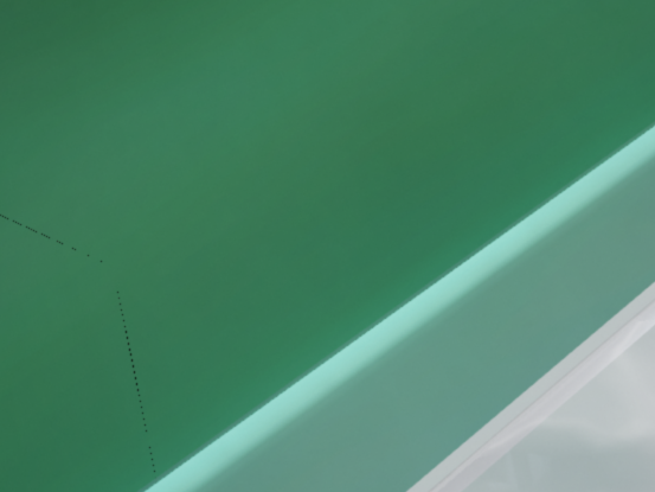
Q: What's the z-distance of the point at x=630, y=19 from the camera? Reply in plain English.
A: About 20.9 cm.
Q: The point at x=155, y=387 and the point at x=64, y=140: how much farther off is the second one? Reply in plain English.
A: Roughly 2.8 cm.
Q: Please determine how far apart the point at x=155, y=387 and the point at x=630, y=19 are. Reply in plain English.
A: Straight line: 10.2 cm.
